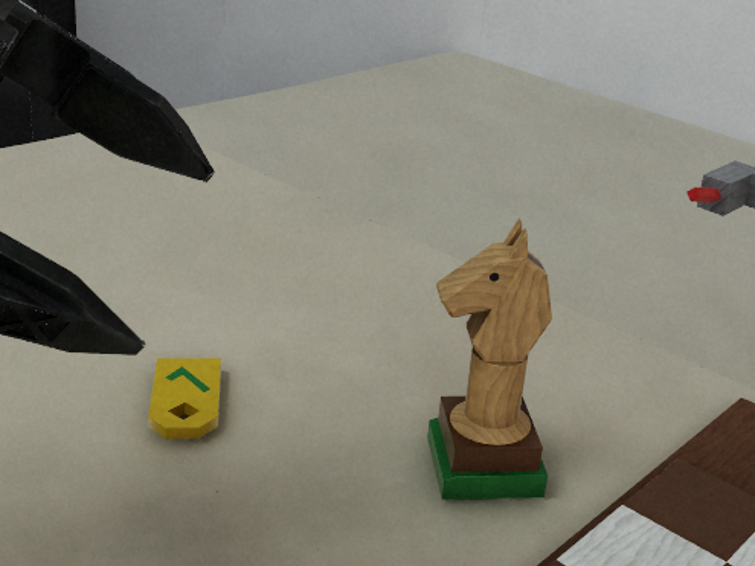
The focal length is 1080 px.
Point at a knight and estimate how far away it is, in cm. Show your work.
Pixel: (499, 432)
Edge pixels: (493, 244), (496, 471)
Size in the image = √((496 − 493)² + (471 − 244)²) = 227 px
Actual size ≈ 9.8 cm
Depth = focal length × actual size ÷ size in the image = 1080 × 9.8 ÷ 227 = 46.6 cm
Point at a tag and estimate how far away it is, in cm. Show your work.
Pixel: (202, 388)
Edge pixels: (151, 398), (219, 398)
Size in the image = 219 − 151 = 68 px
Actual size ≈ 3.0 cm
Depth = focal length × actual size ÷ size in the image = 1080 × 3.0 ÷ 68 = 47.6 cm
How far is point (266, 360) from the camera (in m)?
0.545
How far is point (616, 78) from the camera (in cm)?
106.6
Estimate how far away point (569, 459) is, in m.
0.496
